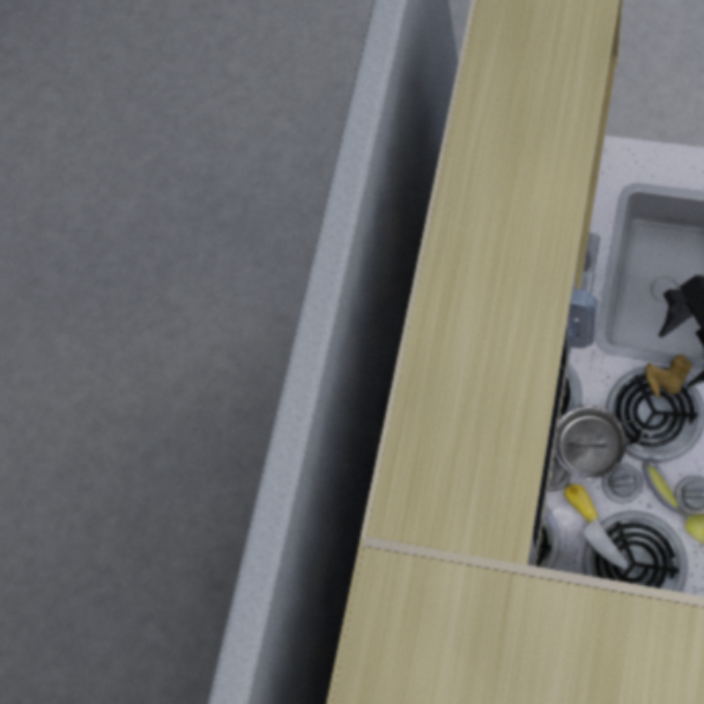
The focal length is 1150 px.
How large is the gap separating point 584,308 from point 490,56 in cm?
29.5

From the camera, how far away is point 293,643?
4.100 feet

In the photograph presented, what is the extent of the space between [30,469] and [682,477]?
134.7cm

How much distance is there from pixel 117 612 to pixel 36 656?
0.553 ft

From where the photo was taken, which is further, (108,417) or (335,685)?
(108,417)

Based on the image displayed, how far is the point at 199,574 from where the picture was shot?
7.231ft

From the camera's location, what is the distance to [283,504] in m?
1.157

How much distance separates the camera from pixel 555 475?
60.02 inches

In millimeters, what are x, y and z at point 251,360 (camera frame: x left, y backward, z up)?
(197, -2313, -16)

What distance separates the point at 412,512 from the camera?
1.101 meters

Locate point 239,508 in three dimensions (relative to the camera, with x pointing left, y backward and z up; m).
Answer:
(0.210, -2.228, -0.297)

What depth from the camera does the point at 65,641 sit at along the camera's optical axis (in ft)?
7.256

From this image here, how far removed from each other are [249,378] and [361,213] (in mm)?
1088

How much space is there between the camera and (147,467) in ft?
7.496

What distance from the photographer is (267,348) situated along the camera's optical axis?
2.314 metres

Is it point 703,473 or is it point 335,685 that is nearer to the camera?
point 335,685
